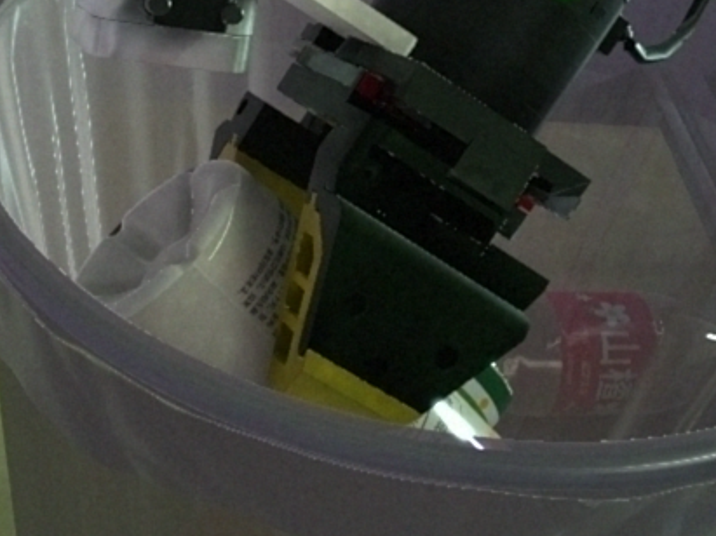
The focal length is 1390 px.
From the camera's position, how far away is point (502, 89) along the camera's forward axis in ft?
1.174

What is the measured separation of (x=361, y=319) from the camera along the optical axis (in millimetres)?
332

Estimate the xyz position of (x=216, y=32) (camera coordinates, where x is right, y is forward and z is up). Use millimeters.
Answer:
(-34, 329, 56)

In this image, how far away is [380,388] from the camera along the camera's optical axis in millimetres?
340

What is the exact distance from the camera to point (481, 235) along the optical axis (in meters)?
0.344

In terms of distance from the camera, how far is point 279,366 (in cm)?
34.5

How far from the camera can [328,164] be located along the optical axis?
33.4 cm

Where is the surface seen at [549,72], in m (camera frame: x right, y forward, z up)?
(0.048, 0.363, 0.050)

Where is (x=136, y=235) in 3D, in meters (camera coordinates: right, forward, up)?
(-0.062, 0.387, 0.009)

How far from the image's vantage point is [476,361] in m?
0.346

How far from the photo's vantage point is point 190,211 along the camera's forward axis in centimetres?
38.0

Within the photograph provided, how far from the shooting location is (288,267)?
35.4 centimetres
